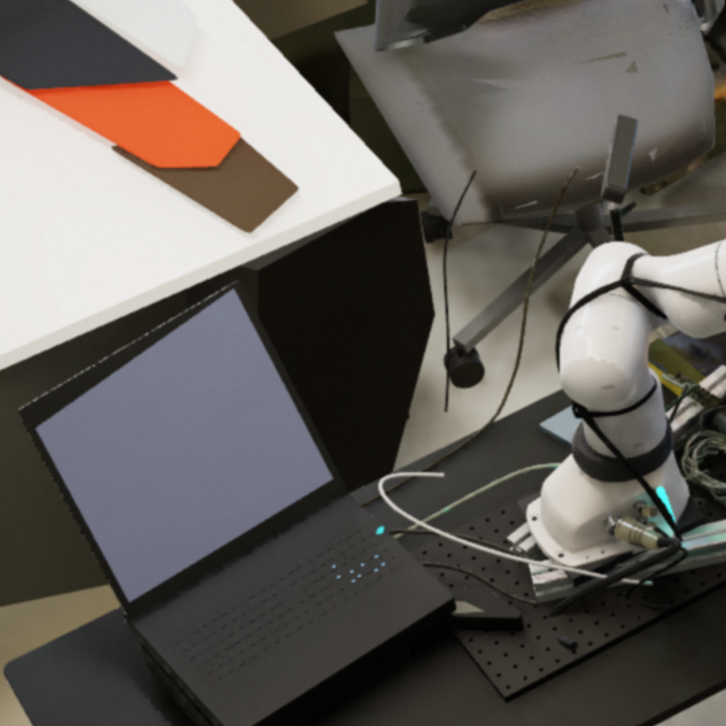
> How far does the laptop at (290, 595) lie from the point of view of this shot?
4.07 m.
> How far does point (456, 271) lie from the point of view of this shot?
5.71 m.
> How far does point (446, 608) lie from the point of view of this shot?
4.02 m.
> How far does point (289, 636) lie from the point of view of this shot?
4.01 m.
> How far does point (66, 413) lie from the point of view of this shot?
4.03 m.
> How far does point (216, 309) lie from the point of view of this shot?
4.10 m.
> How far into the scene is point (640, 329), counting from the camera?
3.84 m.
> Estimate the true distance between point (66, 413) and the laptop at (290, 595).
0.39 m.
